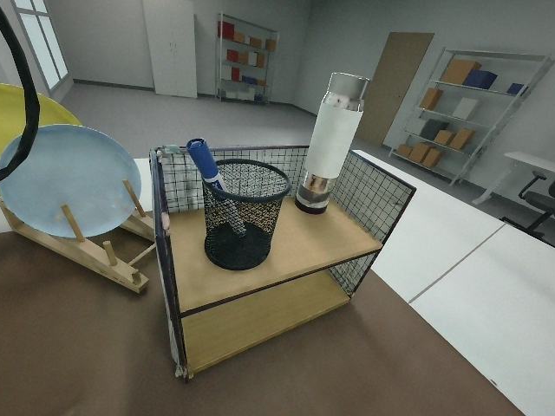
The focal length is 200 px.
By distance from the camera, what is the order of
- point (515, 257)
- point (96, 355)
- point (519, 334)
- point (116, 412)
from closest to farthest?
point (116, 412) < point (96, 355) < point (519, 334) < point (515, 257)

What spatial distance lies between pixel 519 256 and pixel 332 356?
0.78 metres

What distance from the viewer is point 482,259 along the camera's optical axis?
1.953 feet

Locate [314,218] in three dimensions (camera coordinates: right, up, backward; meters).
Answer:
(0.064, -0.018, -0.343)

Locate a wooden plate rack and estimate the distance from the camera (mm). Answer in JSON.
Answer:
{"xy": [136, 281], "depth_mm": 332}

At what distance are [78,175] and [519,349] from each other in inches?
34.06

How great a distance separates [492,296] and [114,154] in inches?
35.18

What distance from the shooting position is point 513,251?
2.165 feet

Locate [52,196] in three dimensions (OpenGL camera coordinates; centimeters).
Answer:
(-34.6, 1.8, -32.4)

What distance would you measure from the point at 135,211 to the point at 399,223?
0.75 m

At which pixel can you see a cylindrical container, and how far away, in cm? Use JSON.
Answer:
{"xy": [329, 123], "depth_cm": 27.1}

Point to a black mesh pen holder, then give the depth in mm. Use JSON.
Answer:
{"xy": [252, 253], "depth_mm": 226}

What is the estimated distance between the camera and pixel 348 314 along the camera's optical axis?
38.2cm

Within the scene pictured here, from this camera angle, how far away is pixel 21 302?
1.019 feet

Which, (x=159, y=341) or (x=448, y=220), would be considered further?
(x=448, y=220)

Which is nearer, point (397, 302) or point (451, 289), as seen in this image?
point (397, 302)

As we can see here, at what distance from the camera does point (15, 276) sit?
34.0cm

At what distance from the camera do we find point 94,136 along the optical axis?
0.36m

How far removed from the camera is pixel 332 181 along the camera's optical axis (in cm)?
32.1

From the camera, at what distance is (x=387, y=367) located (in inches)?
12.59
